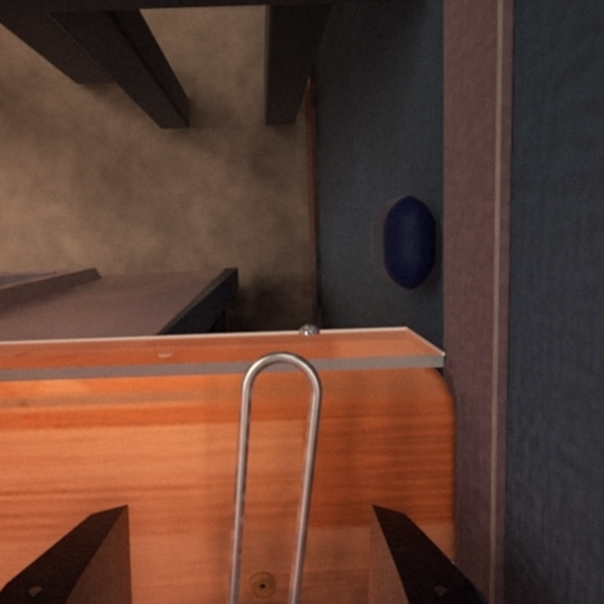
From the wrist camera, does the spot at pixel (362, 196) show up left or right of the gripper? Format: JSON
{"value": "right"}
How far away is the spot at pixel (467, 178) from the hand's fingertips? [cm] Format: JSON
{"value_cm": 10.4}
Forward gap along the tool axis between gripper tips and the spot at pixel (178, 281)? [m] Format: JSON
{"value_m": 0.307}
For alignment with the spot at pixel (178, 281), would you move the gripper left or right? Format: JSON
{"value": "left"}
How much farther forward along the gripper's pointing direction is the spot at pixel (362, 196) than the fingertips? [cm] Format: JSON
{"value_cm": 19.2}
